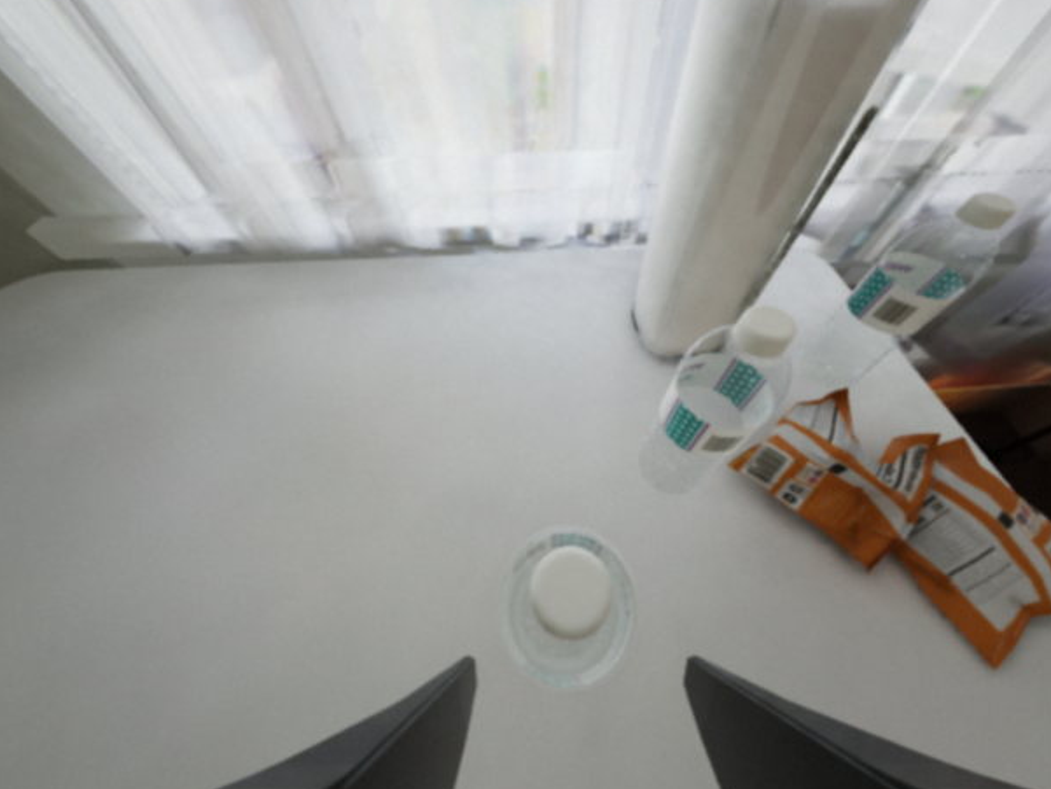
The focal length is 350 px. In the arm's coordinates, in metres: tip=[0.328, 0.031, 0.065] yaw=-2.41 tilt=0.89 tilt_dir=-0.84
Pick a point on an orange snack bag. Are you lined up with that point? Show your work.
Orange snack bag: pixel (882, 516)
Spot straight below the gripper: (576, 662)
Offset right in the image ≈ 0.266 m
Offset up in the image ≈ 0.088 m
Image right, in the arm's axes = (cos(yaw), sin(yaw)) = (cos(-2.41), sin(-2.41)) = (-0.744, -0.668)
Image up, in the arm's axes = (-sin(yaw), cos(yaw)) = (0.668, -0.744)
Move = offset right * image right + offset up * image up = 0.266 * (-0.744, -0.668) + 0.088 * (0.668, -0.744) = (-0.139, -0.243) m
Goal = tip + move = (0.328, 0.031) + (-0.139, -0.243) = (0.189, -0.212) m
Distance to move = sqrt((-0.139)^2 + (-0.243)^2) = 0.280 m
Lined up (within 0.02 m)? 0.280 >= 0.02, so no
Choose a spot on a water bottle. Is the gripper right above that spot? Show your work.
Water bottle: pixel (927, 282)
Spot straight below the gripper: (576, 662)
Offset right in the image ≈ 0.287 m
Offset up in the image ≈ 0.239 m
Image right, in the arm's axes = (cos(yaw), sin(yaw)) = (cos(-2.41), sin(-2.41)) = (-0.744, -0.668)
Image up, in the arm's axes = (-sin(yaw), cos(yaw)) = (0.668, -0.744)
Move = offset right * image right + offset up * image up = 0.287 * (-0.744, -0.668) + 0.239 * (0.668, -0.744) = (-0.054, -0.370) m
Goal = tip + move = (0.328, 0.031) + (-0.054, -0.370) = (0.274, -0.339) m
Distance to move = sqrt((-0.054)^2 + (-0.370)^2) = 0.374 m
Lined up (within 0.02 m)? 0.374 >= 0.02, so no
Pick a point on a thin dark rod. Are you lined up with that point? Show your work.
Thin dark rod: pixel (843, 153)
Spot straight below the gripper: (576, 662)
Offset right in the image ≈ 0.189 m
Offset up in the image ≈ 0.281 m
Image right, in the arm's axes = (cos(yaw), sin(yaw)) = (cos(-2.41), sin(-2.41)) = (-0.744, -0.668)
Image up, in the arm's axes = (-sin(yaw), cos(yaw)) = (0.668, -0.744)
Move = offset right * image right + offset up * image up = 0.189 * (-0.744, -0.668) + 0.281 * (0.668, -0.744) = (0.047, -0.335) m
Goal = tip + move = (0.328, 0.031) + (0.047, -0.335) = (0.375, -0.304) m
Distance to move = sqrt(0.047^2 + (-0.335)^2) = 0.338 m
Lined up (within 0.02 m)? 0.338 >= 0.02, so no
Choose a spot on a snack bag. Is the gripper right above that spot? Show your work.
Snack bag: pixel (978, 560)
Spot straight below the gripper: (576, 662)
Offset right in the image ≈ 0.333 m
Offset up in the image ≈ 0.056 m
Image right, in the arm's axes = (cos(yaw), sin(yaw)) = (cos(-2.41), sin(-2.41)) = (-0.744, -0.668)
Image up, in the arm's axes = (-sin(yaw), cos(yaw)) = (0.668, -0.744)
Move = offset right * image right + offset up * image up = 0.333 * (-0.744, -0.668) + 0.056 * (0.668, -0.744) = (-0.210, -0.264) m
Goal = tip + move = (0.328, 0.031) + (-0.210, -0.264) = (0.118, -0.233) m
Distance to move = sqrt((-0.210)^2 + (-0.264)^2) = 0.337 m
Lined up (within 0.02 m)? 0.337 >= 0.02, so no
